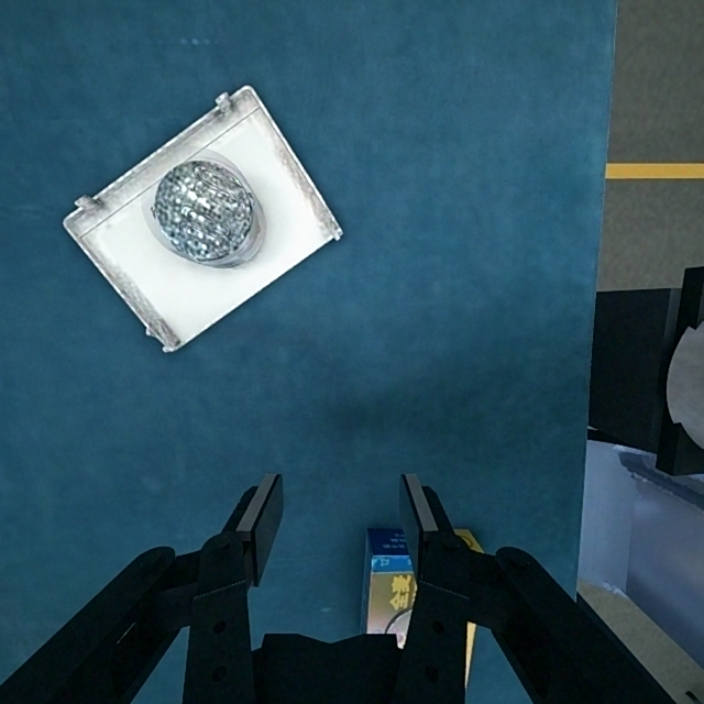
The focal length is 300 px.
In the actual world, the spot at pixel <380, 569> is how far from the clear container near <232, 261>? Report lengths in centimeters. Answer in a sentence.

It's about 23.3 cm.

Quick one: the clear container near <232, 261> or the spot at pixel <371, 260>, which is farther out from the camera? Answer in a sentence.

The farther one is the spot at pixel <371, 260>.

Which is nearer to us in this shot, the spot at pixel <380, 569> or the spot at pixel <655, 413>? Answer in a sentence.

Pretty sure it's the spot at pixel <380, 569>.

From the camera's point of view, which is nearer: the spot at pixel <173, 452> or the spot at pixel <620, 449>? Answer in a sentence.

The spot at pixel <173, 452> is nearer the lens.

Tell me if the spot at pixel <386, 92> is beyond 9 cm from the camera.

Yep.

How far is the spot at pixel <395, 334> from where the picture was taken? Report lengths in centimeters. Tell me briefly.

About 22.1 cm.

